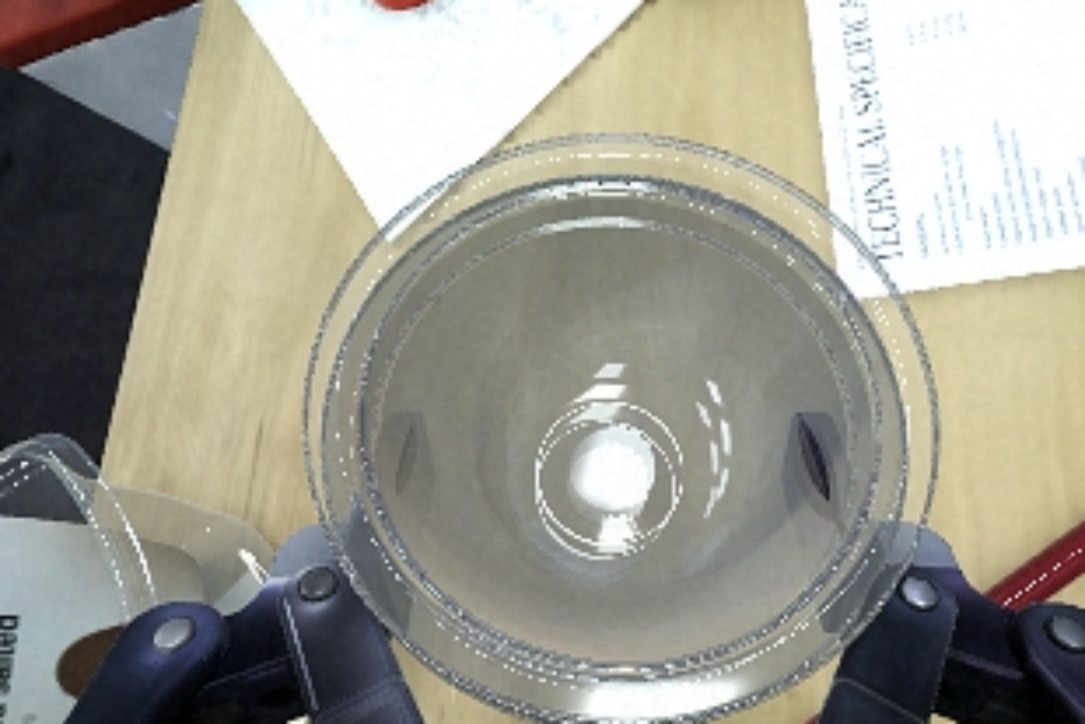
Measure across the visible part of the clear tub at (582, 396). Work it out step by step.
Physical span ≈ 9.4 cm
Opposite edges: (305, 431), (941, 431)
Span in pixels = 941 - 305 = 636 px
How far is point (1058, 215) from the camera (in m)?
0.260
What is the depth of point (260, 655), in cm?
9.9
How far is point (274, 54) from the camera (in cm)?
46.5
